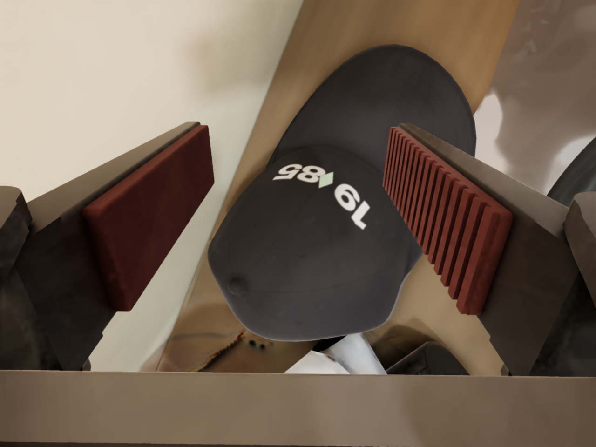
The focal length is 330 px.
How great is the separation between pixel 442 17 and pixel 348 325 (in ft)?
0.757

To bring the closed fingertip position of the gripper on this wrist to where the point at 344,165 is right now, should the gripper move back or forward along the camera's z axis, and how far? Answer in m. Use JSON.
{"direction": "forward", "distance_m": 0.093}

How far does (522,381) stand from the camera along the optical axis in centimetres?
2.4

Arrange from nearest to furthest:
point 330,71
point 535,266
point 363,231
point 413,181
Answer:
point 535,266 → point 413,181 → point 363,231 → point 330,71

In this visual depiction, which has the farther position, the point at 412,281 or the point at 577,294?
the point at 412,281

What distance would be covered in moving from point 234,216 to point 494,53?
214mm

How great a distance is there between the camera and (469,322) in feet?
0.780

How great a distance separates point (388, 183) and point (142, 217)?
0.080 metres

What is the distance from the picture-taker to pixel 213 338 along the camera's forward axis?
1.017 feet

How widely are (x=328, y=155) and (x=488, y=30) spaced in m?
0.147

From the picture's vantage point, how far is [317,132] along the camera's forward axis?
0.243m

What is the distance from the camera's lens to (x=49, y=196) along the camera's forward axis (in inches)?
2.16

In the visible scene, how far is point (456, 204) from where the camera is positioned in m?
0.065

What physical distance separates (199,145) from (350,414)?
0.315ft

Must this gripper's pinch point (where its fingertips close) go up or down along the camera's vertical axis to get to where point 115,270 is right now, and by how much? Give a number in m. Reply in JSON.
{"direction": "down", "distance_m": 0.034}

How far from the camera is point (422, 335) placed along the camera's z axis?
9.78 inches

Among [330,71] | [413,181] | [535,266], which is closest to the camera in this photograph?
[535,266]

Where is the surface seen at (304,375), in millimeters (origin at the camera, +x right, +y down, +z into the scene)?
(1, 11, 25)

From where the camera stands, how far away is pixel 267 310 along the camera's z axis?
0.193 meters

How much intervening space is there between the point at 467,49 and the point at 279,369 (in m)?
0.292

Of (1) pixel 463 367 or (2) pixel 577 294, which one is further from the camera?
(1) pixel 463 367

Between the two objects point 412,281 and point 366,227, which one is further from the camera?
point 412,281

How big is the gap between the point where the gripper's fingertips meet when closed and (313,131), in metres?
0.132

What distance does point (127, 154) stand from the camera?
3.04 inches

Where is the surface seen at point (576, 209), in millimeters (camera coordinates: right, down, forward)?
(35, -2, 42)

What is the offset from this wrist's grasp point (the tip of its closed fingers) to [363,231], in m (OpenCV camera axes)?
(0.039, 0.031, 0.076)

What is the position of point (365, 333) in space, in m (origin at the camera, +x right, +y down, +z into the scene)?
(0.054, 0.087, 0.262)
